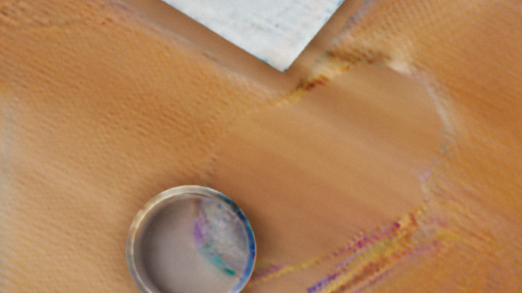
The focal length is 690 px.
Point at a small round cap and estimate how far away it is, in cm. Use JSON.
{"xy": [178, 241], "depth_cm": 15.2}
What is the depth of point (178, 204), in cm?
15.3
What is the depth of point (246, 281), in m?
0.14
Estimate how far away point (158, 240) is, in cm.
15.2
